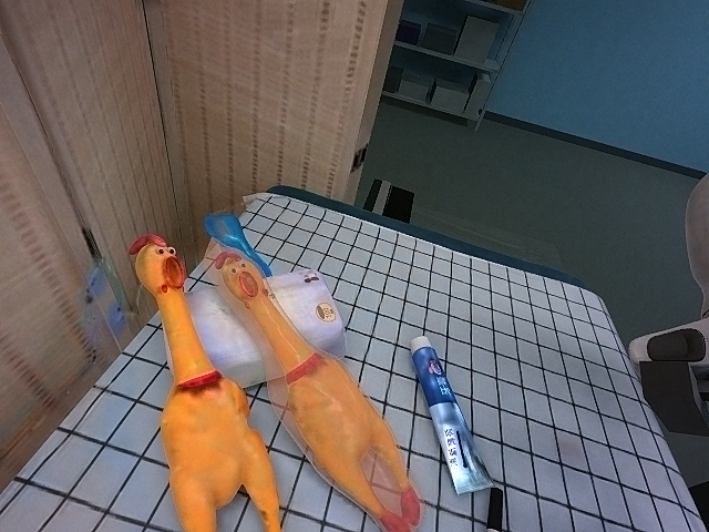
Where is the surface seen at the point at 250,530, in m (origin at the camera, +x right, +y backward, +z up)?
(-0.097, -0.332, -0.247)

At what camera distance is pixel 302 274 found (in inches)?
18.26

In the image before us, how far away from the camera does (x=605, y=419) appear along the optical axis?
0.498 metres

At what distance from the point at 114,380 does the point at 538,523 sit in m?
0.495

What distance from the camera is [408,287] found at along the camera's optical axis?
1.999 ft

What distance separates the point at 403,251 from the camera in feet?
2.229

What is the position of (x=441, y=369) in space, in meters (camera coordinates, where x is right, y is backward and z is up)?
(0.115, -0.468, -0.137)

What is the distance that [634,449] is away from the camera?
474 millimetres

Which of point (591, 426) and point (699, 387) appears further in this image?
point (591, 426)

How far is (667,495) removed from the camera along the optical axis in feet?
1.433

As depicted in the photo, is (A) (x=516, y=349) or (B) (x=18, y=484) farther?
(A) (x=516, y=349)

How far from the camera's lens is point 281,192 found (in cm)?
73.9

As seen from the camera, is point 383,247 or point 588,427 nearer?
point 588,427

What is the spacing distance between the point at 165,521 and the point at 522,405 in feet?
1.434

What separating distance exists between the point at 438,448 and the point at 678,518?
0.970 ft

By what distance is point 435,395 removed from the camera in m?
0.443

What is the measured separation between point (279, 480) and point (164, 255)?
255mm
